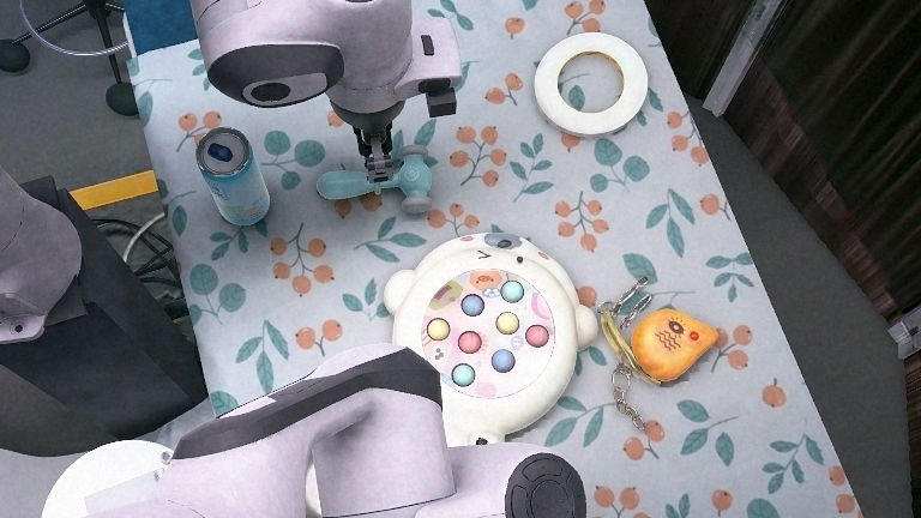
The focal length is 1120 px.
- distance camera the light blue toy hammer
(Unit: feet)
- 4.1 feet, roughly.
- What's the light blue drink can's width (feet)?
- That'd be about 0.2 feet.
- How much distance separates the camera from the light blue drink can (feet)?
- 3.8 feet from the camera.
- Would the white tape roll make it through a 0.31 feet-wide passage? Reply YES or NO.
- NO
